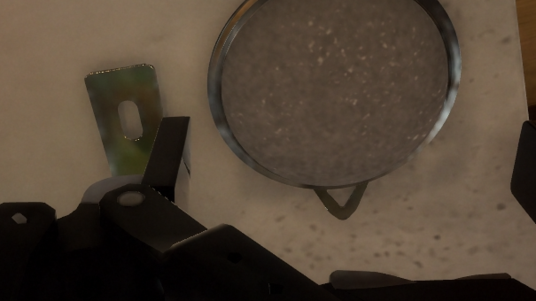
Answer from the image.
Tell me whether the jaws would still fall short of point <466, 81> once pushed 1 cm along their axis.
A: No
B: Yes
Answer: B
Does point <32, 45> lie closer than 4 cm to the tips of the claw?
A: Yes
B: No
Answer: B
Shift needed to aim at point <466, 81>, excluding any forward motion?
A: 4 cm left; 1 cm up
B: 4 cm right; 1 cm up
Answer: B
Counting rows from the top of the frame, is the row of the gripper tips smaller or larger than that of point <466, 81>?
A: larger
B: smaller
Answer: A
